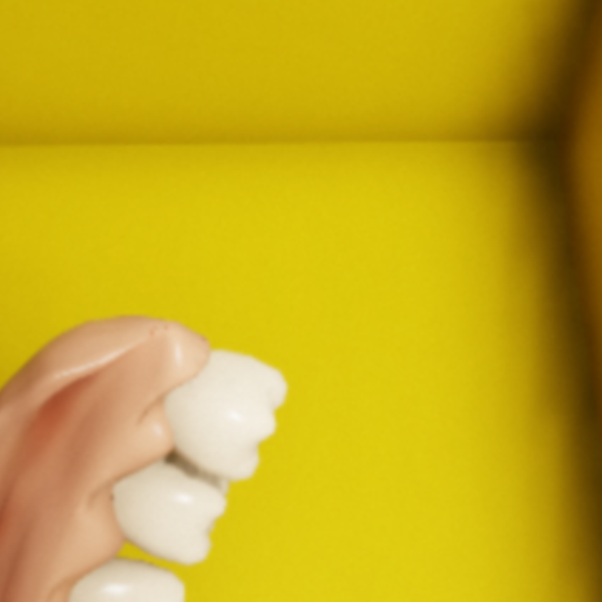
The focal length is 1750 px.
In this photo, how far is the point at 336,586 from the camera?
0.17 metres

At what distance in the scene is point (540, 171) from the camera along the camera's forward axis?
19.9 centimetres

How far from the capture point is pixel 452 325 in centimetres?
18.7

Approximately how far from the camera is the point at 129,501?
0.354ft

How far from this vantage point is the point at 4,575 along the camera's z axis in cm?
10.9

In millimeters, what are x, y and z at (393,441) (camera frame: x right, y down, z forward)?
(9, 14, 179)

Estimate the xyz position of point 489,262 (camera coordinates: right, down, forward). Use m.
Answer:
(0.020, -0.004, 0.192)

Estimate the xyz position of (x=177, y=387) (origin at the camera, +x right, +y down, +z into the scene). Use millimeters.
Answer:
(-7, 5, 104)

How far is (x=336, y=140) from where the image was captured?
0.654 feet

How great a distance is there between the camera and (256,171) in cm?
19.7

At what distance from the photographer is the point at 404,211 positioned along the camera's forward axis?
0.20 meters

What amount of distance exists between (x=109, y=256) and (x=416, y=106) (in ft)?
0.12

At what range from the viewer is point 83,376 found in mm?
100
